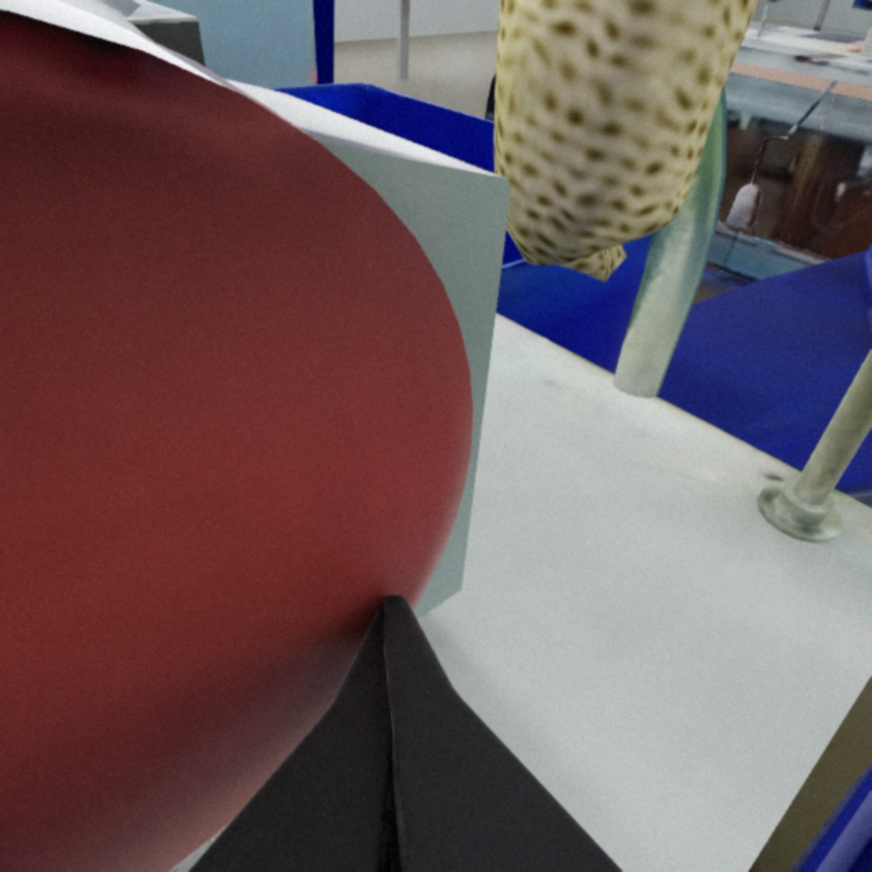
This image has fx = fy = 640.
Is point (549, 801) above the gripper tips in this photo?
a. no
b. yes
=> a.
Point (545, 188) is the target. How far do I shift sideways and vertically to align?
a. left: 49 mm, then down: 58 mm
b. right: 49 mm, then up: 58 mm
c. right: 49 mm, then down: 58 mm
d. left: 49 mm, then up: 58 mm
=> b.
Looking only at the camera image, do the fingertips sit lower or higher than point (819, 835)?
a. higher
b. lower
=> a.
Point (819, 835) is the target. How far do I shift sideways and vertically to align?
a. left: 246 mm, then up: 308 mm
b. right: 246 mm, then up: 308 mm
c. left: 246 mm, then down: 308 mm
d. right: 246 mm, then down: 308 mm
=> d.
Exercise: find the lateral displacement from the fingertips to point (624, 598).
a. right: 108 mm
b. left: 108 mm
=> a.
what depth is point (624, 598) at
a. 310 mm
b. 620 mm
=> a.
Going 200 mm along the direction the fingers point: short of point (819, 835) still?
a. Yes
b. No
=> b.
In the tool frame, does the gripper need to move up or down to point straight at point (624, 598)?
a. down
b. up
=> a.
